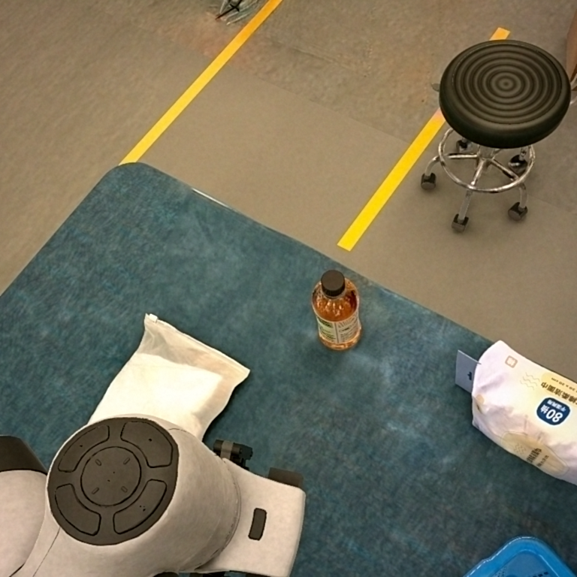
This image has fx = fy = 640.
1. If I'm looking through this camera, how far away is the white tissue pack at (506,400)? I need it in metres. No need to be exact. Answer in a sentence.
Its depth is about 0.8 m.
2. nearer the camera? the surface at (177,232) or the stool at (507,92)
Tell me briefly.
the surface at (177,232)
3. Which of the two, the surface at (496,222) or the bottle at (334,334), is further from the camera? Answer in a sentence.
The surface at (496,222) is further away.
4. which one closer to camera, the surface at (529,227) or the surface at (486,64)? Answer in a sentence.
The closer one is the surface at (486,64).
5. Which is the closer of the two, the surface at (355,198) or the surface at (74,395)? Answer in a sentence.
The closer one is the surface at (74,395).
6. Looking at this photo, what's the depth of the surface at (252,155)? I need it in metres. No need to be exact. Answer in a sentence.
It's 2.1 m away.
